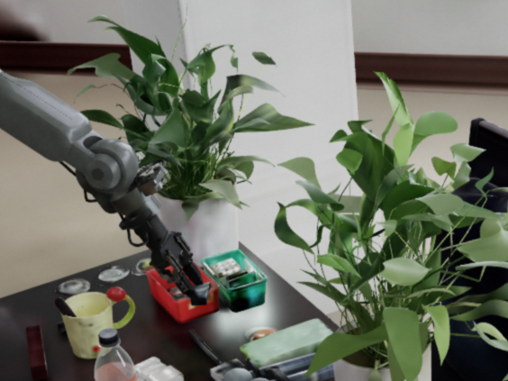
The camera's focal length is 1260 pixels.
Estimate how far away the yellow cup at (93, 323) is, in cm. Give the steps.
Physical size ~ 13.3 cm
Opposite edges: (66, 331), (134, 312)
Apparent size = sqrt((134 - 66)**2 + (331 - 312)**2) = 71 px
Distance from the camera = focal length * physical size / apparent size = 1260 * 13.3 / 71 = 236.0 cm
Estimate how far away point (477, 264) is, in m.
1.734
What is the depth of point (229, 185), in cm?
243.8
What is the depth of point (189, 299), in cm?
238.5
